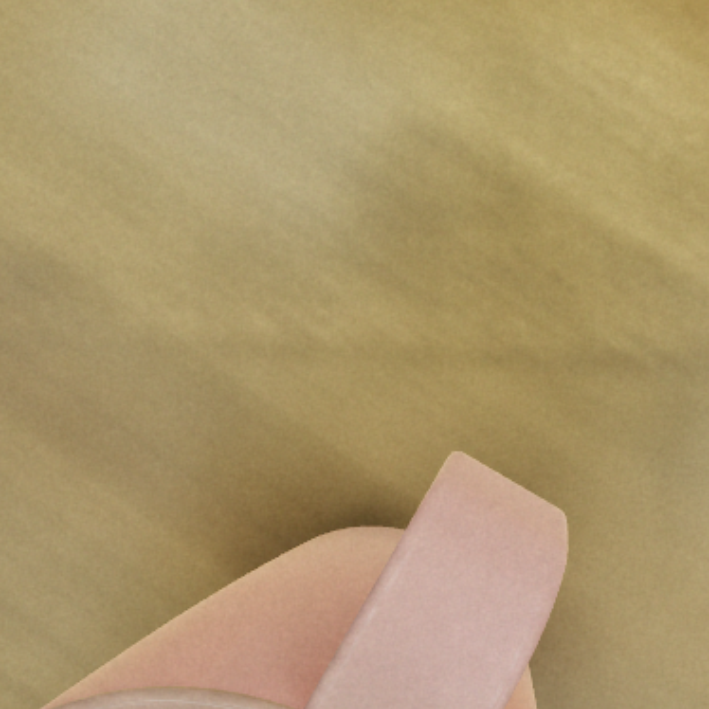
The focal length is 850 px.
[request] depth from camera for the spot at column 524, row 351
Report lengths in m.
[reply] Approximately 0.127 m.
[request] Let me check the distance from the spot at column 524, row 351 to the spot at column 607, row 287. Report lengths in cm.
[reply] approx 1.6 cm
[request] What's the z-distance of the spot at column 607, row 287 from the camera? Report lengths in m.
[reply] About 0.123 m.
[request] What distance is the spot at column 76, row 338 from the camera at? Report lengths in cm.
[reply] About 14.7 cm from the camera.
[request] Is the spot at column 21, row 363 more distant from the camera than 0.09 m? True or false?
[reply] true
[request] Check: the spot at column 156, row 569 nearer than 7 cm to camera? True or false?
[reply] false
